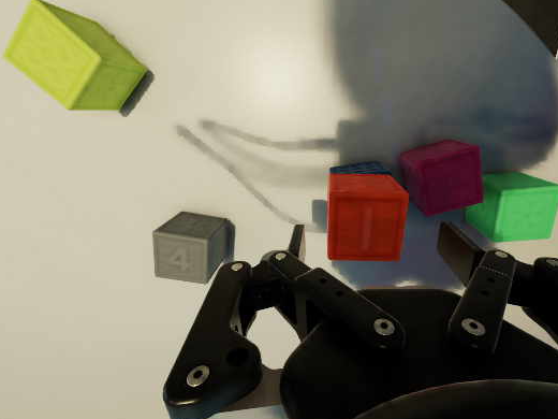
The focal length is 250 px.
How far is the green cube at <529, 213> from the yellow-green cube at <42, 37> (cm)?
They're about 41.9 centimeters apart.
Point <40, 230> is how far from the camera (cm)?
The depth is 36.2 centimeters.
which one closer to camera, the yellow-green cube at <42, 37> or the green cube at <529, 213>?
The green cube, by the look of it.
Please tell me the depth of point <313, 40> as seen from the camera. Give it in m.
Maybe 0.219 meters.
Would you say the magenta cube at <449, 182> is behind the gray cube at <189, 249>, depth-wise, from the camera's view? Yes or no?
no
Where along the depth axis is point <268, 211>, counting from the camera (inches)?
I'd say 11.5 inches.
